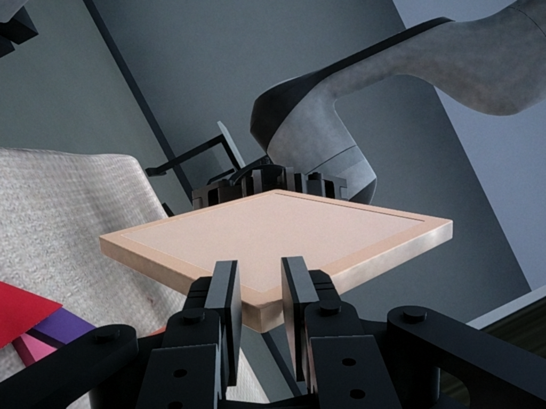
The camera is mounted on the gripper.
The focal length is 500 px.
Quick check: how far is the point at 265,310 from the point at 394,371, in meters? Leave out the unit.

0.057

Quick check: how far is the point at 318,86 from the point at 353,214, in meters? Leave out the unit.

0.338

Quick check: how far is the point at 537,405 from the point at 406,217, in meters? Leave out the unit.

0.166

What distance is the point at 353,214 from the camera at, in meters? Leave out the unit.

0.255

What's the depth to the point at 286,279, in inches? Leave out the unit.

5.6

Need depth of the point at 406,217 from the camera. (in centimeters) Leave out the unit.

24.4

